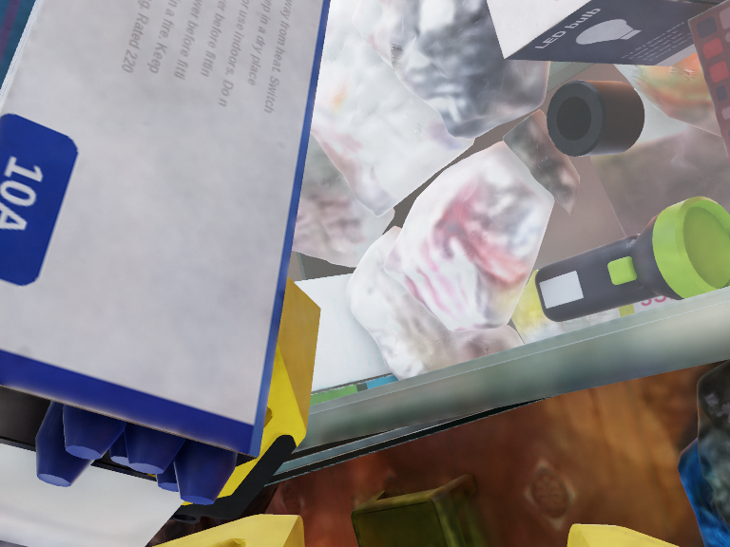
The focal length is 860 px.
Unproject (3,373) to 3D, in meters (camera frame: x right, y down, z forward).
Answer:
(-0.054, 0.015, 0.129)

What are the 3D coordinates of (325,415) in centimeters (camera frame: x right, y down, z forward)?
(-1.3, 4.8, 29.1)

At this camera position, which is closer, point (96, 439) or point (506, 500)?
point (96, 439)

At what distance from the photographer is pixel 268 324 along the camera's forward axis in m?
0.159

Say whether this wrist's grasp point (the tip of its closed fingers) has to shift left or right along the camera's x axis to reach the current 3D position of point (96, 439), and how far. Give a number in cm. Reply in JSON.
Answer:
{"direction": "left", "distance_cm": 5.1}

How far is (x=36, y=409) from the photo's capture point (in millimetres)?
156

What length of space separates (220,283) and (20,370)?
0.128 feet

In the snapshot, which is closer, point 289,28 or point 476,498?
point 289,28

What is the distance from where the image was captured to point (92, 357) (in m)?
0.137

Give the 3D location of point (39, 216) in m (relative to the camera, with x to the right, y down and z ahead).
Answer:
(-0.054, -0.009, 0.141)

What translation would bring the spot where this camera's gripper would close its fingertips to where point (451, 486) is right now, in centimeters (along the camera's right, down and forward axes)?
(13.8, 32.5, 133.7)

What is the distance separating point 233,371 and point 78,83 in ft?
0.194

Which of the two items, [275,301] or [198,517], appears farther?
[198,517]

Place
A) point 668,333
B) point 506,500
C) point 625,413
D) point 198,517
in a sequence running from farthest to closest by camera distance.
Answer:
point 506,500
point 625,413
point 198,517
point 668,333

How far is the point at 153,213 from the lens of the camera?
0.153 metres

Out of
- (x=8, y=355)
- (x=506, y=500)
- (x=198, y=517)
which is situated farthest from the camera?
(x=506, y=500)

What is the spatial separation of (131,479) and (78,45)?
0.081 metres

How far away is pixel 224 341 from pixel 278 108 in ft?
0.180

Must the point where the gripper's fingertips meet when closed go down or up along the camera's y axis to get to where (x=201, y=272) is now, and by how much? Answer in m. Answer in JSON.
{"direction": "up", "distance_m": 0.032}

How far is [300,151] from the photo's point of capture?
17.9 centimetres

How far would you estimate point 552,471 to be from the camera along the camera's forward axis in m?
1.308

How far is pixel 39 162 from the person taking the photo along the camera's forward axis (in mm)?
144

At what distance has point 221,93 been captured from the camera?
0.172 meters

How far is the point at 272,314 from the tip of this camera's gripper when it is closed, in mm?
75

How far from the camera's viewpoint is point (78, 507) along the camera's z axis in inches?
6.48
